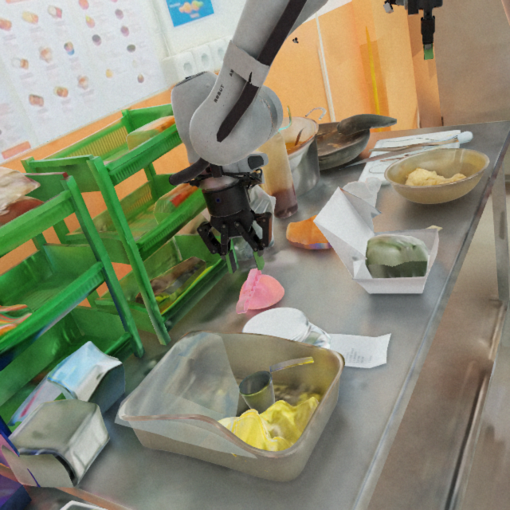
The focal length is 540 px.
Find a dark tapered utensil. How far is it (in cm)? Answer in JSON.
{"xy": [371, 120], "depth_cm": 166.6}
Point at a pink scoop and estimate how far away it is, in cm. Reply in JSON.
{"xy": [250, 295], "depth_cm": 100.8}
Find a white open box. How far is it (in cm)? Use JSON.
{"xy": [335, 223], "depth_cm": 101.1}
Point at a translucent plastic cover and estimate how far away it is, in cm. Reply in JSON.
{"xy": [199, 364], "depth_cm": 82.3}
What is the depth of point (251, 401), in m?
0.764
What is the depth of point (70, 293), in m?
0.872
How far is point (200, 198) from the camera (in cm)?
109.7
